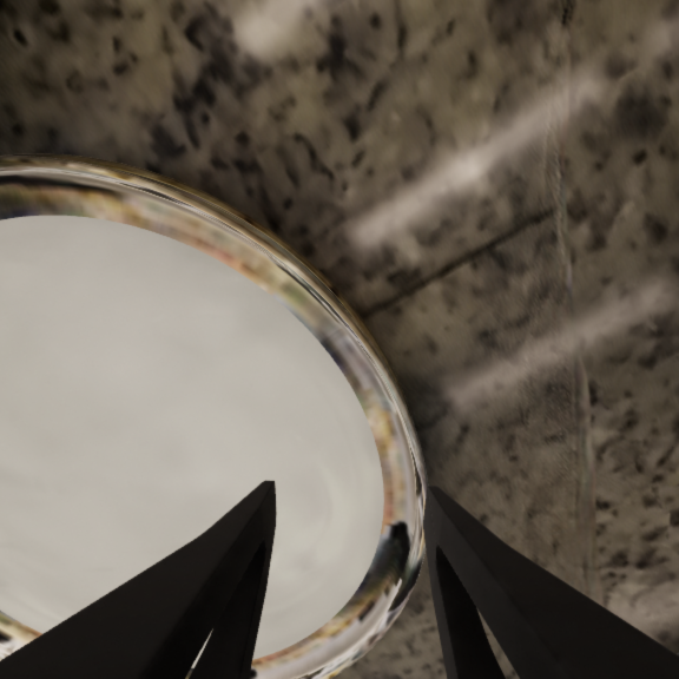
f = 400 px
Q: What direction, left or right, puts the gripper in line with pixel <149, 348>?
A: left
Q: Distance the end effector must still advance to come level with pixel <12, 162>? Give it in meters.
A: 0.078 meters along the approach axis.
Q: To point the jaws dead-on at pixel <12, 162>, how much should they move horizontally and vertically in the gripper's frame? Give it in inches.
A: Shift 5.2 inches to the left and 3.7 inches up.
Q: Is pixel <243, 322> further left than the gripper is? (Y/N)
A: Y.
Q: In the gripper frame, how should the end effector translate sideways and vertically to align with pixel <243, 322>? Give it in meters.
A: Aligning the claw with pixel <243, 322> in the gripper frame takes 0.050 meters to the left and 0.025 meters up.
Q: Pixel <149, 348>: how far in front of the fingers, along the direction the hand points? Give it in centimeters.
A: Around 9.1 centimeters forward.
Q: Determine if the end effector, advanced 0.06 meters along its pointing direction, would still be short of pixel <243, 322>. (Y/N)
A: Y.
